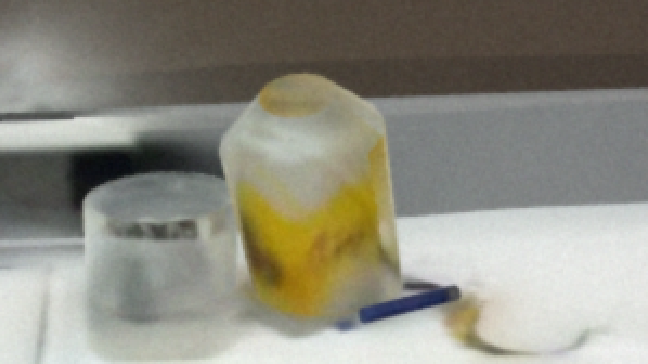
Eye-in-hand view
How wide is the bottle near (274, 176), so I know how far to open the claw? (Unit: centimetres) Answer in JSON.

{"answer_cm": 6.6}

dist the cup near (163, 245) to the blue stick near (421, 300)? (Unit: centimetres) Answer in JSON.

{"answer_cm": 11.3}

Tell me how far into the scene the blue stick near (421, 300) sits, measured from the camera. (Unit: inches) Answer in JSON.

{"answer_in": 21.9}

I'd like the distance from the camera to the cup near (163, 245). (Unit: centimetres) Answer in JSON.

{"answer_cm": 54.2}

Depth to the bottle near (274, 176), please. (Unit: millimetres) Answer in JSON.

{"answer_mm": 514}

